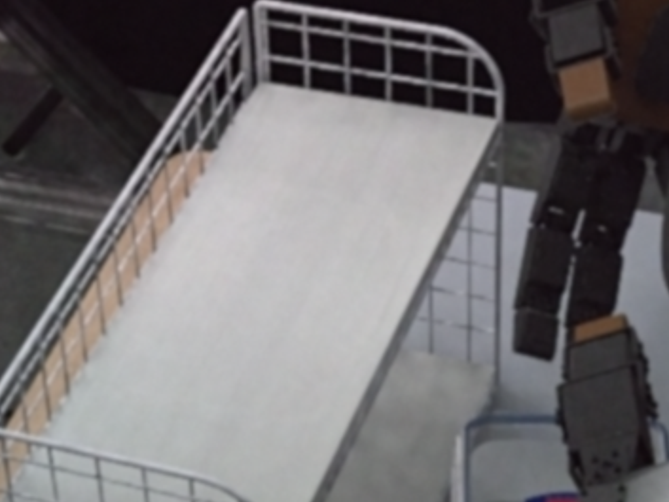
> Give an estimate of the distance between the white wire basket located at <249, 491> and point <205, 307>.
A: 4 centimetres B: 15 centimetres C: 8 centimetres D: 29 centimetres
B: 15 centimetres
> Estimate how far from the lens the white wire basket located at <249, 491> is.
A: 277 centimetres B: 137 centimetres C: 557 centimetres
B: 137 centimetres
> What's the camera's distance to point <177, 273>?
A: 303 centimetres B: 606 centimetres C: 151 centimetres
C: 151 centimetres
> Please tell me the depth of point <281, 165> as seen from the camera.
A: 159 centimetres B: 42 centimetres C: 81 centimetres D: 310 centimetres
A: 159 centimetres
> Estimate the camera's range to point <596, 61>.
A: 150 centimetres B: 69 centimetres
A: 150 centimetres
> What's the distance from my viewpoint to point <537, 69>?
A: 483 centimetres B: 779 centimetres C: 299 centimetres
C: 299 centimetres
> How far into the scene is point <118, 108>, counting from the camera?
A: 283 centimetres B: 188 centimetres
A: 283 centimetres
